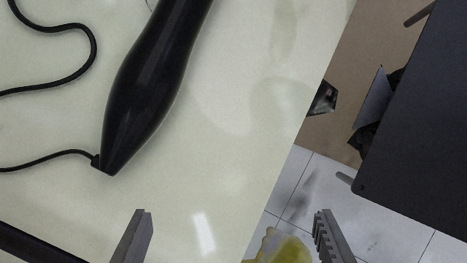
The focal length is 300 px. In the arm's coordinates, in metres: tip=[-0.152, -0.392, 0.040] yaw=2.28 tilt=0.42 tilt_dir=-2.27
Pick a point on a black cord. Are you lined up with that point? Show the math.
Black cord: at (12, 5)
Spot straight below the gripper: (243, 177)
Gap right in the image: about -0.192 m
Gap up in the image: about 0.143 m
Image right, in the arm's axes = (cos(yaw), sin(yaw)) = (cos(2.28), sin(2.28)) = (-0.651, 0.759)
Image up, in the arm's axes = (-sin(yaw), cos(yaw)) = (-0.759, -0.651)
Move = gap right * image right + gap up * image up = -0.192 * (-0.651, 0.759) + 0.143 * (-0.759, -0.651) = (0.016, -0.239) m
New position = tip + move = (-0.152, -0.392) + (0.016, -0.239) = (-0.136, -0.631) m
Length of the move = sqrt(0.016^2 + (-0.239)^2) = 0.240 m
Lined up (within 0.02 m)? 0.240 >= 0.02, so no
